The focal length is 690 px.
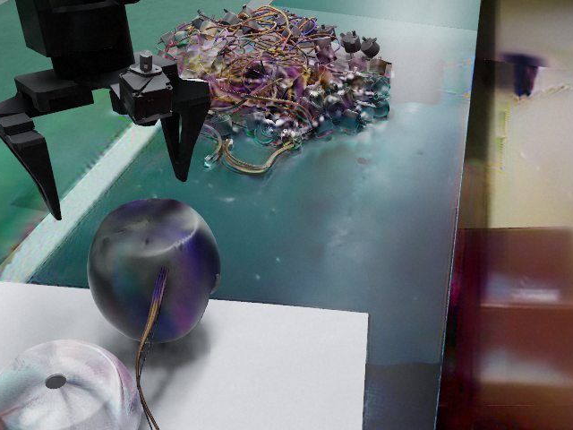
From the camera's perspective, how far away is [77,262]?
2.120 ft

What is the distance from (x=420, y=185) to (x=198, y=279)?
34.6 centimetres

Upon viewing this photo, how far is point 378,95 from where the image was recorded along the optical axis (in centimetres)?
88.8

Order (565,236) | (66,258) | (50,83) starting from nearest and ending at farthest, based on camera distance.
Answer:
(50,83) < (66,258) < (565,236)

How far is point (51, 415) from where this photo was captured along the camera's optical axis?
1.479ft

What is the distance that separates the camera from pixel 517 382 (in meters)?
1.180

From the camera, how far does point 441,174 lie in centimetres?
79.0

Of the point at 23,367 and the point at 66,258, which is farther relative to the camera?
the point at 66,258

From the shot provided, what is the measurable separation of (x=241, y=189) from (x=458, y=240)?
0.882 m

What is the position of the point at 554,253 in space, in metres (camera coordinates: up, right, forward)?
(-0.087, 0.598, 1.517)

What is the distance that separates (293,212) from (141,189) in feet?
0.551

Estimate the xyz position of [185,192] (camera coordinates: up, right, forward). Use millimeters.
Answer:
(25, -109, 746)

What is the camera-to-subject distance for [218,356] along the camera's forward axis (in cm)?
55.2

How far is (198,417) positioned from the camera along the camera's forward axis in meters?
0.504

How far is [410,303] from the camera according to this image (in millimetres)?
612

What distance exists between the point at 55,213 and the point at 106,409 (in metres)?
0.147

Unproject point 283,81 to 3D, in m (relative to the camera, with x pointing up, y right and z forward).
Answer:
(0.171, -0.004, 0.880)

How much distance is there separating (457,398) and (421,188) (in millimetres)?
520

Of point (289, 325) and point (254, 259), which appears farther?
point (254, 259)

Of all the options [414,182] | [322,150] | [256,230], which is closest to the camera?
[256,230]

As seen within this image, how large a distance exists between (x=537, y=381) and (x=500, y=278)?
0.339m

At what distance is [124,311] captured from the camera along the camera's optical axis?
0.505m
